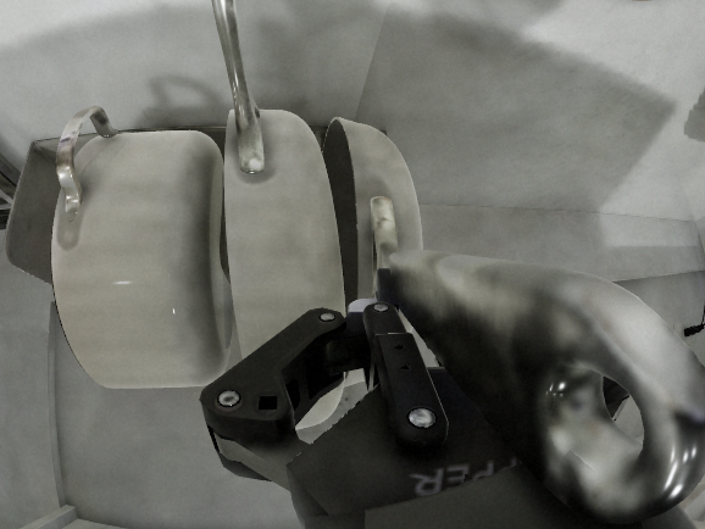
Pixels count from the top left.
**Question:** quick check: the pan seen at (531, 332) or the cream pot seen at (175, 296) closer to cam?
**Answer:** The pan

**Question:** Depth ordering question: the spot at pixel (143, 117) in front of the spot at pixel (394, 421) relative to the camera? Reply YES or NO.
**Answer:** NO

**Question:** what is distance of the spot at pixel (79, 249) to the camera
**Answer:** Approximately 8.0 inches

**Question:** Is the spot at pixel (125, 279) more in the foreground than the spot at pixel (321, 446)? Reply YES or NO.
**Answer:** NO

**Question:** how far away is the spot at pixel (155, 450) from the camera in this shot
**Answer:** Approximately 16.6 inches

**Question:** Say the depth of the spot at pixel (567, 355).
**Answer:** Approximately 1.2 inches

